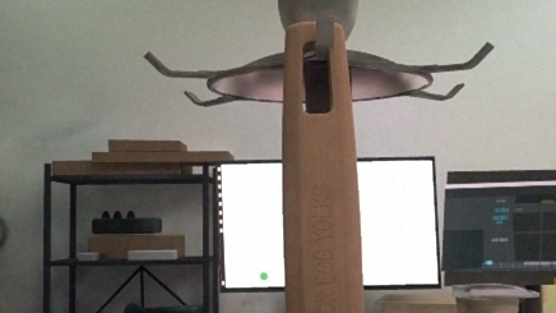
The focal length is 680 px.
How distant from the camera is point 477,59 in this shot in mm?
217

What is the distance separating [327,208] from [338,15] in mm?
85

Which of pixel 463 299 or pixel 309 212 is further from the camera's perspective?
pixel 463 299

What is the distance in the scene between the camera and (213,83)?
0.795 feet

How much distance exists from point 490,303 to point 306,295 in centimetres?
164.4

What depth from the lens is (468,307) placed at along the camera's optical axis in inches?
67.75

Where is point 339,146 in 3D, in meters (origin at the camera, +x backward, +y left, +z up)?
(-0.193, -0.018, 0.003)

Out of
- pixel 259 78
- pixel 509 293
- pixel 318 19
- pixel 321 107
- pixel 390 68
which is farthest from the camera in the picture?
pixel 509 293

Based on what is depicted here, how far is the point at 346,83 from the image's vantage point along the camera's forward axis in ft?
0.646

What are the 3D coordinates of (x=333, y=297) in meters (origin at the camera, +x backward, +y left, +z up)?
(-0.188, -0.016, -0.039)

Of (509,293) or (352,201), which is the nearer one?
(352,201)

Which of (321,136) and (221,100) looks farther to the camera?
(221,100)

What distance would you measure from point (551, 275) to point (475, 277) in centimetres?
20.9

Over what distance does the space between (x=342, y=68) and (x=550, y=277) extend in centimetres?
185.9

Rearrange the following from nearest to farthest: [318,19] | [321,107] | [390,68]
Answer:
[318,19]
[390,68]
[321,107]

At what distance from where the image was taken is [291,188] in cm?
19.3

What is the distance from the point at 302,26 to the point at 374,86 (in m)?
0.085

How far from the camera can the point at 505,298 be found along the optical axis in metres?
1.701

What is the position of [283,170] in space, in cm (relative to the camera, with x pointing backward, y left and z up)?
(-19.6, -0.2, -0.4)

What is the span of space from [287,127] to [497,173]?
6.043 feet

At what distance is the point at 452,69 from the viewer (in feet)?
0.732

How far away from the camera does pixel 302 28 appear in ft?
0.647

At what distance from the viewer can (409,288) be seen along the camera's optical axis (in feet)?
5.927
